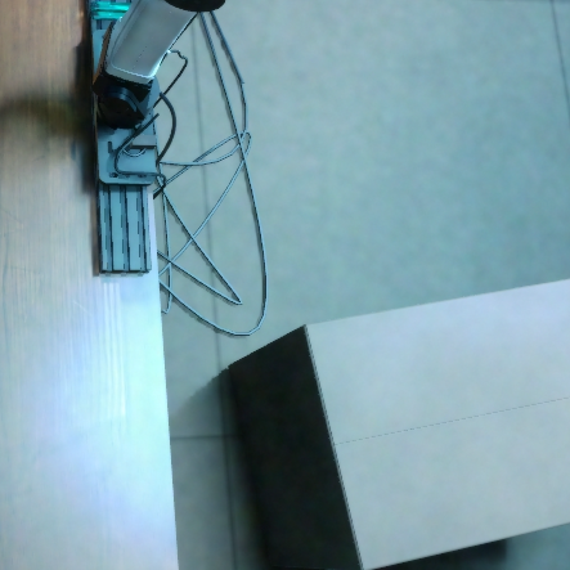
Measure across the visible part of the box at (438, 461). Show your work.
True size ≈ 37.9 cm
Edges: (405, 306), (458, 549)
Size in pixels = √((458 - 405)² + (549 - 306)²) = 249 px
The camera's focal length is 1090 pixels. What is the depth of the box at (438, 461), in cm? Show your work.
Distance = focal length · true size / size in pixels = 1090 · 37.9 / 249 = 165.9 cm
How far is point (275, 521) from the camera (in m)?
1.960
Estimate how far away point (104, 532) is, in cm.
124.9
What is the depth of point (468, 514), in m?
1.678
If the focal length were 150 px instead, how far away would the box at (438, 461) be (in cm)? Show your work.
Distance = focal length · true size / size in pixels = 150 · 37.9 / 249 = 22.8 cm
